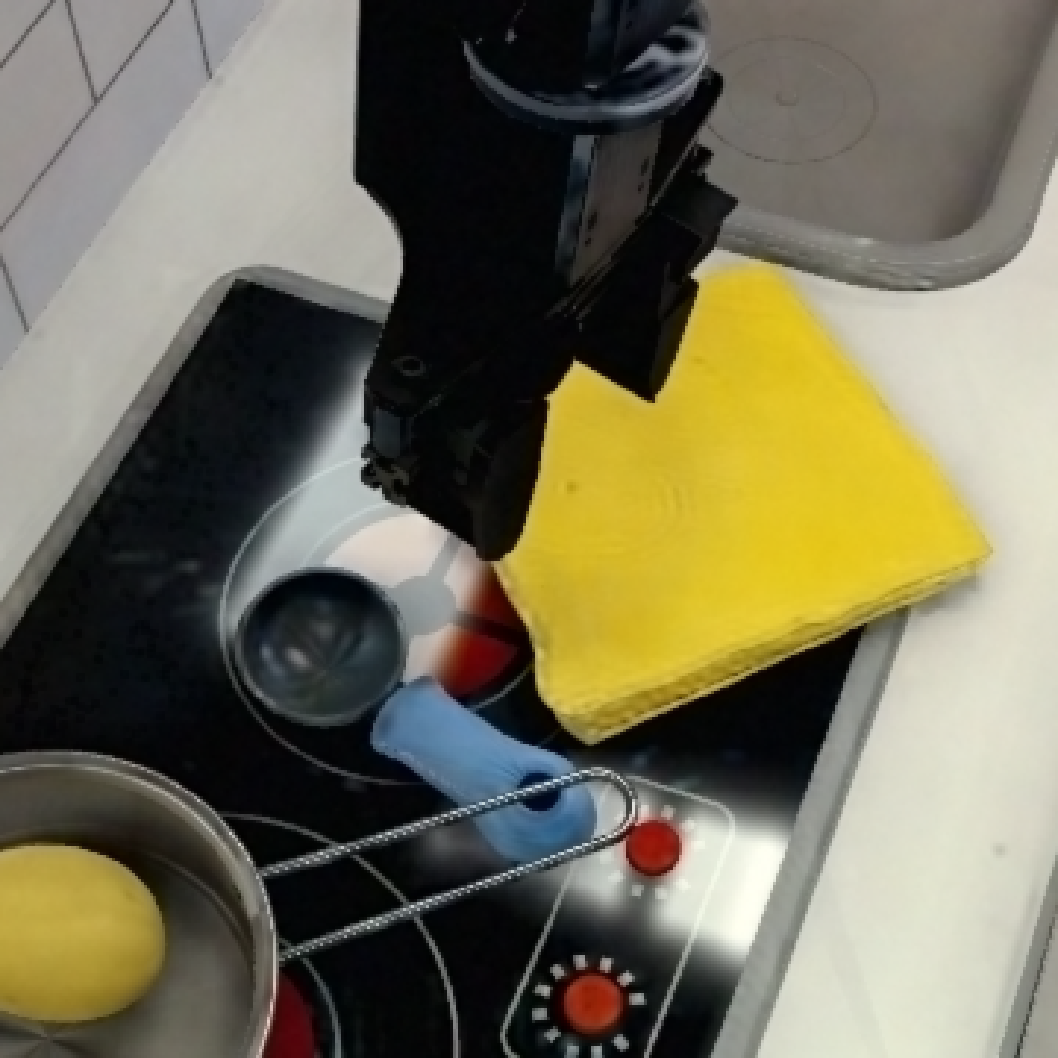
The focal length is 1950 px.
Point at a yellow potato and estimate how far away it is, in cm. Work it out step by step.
Location: (77, 941)
Endpoints: (45, 846), (45, 1019)
Size in pixels = 1019 - 846 = 173 px
True size ≈ 3.3 cm
Distance = focal length × true size / size in pixels = 1950 × 3.3 / 173 = 37.2 cm
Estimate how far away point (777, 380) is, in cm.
47.7
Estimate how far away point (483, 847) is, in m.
0.415
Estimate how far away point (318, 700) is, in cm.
43.1
